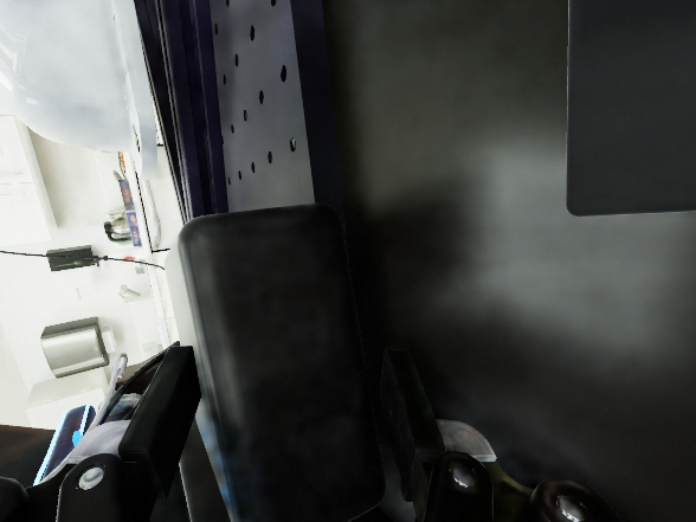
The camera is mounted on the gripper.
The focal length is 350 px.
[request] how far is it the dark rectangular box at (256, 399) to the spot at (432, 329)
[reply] As the crow flies, the dark rectangular box at (256, 399) to the spot at (432, 329) is 5.6 centimeters.
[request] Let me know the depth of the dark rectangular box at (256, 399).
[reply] The dark rectangular box at (256, 399) lies at roughly 8.8 centimeters from the camera.
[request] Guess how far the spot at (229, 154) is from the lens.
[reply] Seen from the camera, the spot at (229, 154) lies at a depth of 21.2 centimeters.
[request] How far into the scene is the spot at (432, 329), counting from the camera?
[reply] Measured from the camera, the spot at (432, 329) is 10.9 centimeters away.
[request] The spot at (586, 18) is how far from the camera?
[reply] From where the picture was taken, the spot at (586, 18) is about 5.4 centimeters away.
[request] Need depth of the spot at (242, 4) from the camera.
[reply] The range from the camera to the spot at (242, 4) is 15.6 centimeters.
